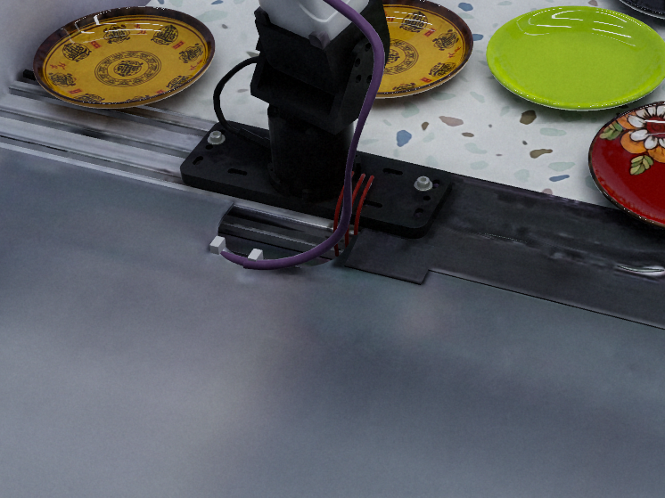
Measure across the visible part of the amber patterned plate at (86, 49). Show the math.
Physical size ≈ 15.1 cm
Opposite edges: (33, 69), (215, 46)
Size in the image = √((215 - 33)² + (69 - 46)²) = 183 px
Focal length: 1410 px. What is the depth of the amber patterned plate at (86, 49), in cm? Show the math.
Depth = focal length · physical size / size in the image = 1410 · 15.1 / 183 = 116.3 cm
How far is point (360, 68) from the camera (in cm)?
98.1
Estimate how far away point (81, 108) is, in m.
1.163
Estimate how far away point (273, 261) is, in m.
0.981
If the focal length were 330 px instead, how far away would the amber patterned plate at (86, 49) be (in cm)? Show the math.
Depth = focal length · physical size / size in the image = 330 · 15.1 / 183 = 27.2 cm
